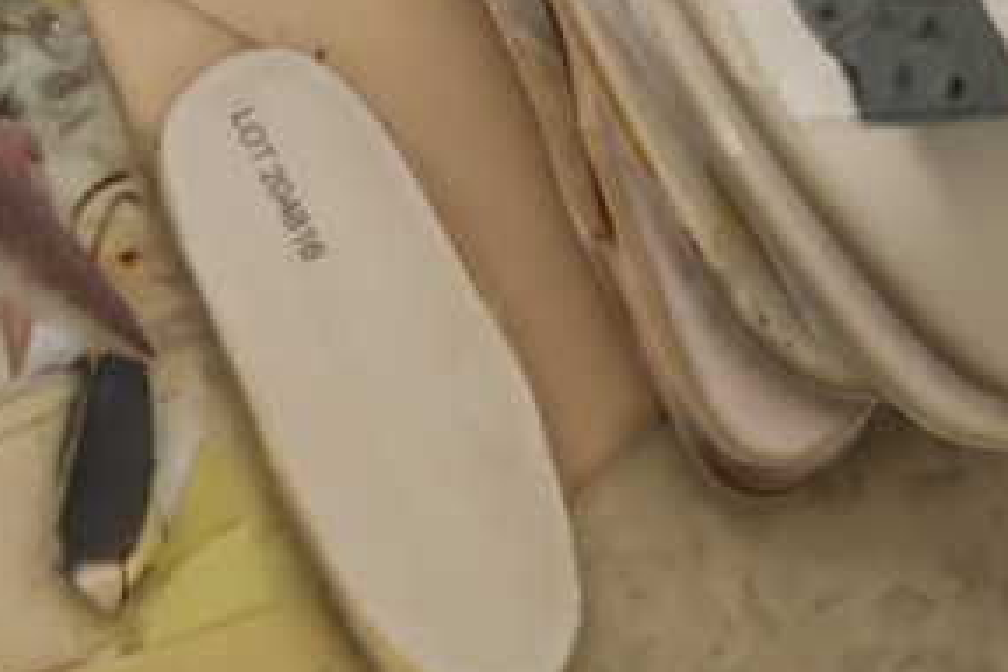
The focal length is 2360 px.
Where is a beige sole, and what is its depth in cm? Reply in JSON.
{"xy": [453, 428], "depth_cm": 81.2}
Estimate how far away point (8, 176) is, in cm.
82.5
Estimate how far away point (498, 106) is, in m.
0.84
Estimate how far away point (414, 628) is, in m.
0.80
